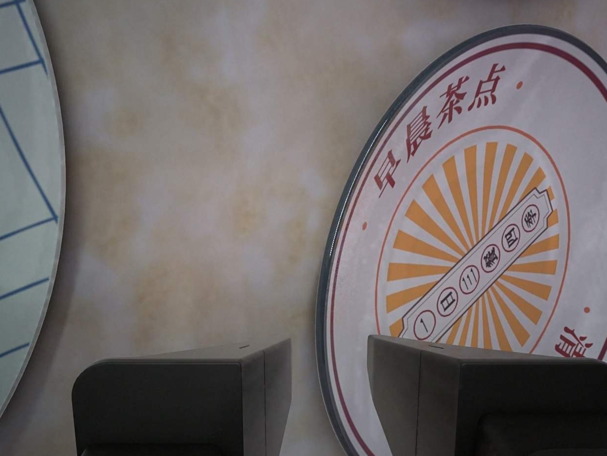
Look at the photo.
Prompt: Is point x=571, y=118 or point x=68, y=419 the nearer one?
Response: Point x=68, y=419

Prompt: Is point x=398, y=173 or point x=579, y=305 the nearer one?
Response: Point x=398, y=173

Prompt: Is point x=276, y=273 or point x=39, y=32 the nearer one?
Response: Point x=39, y=32

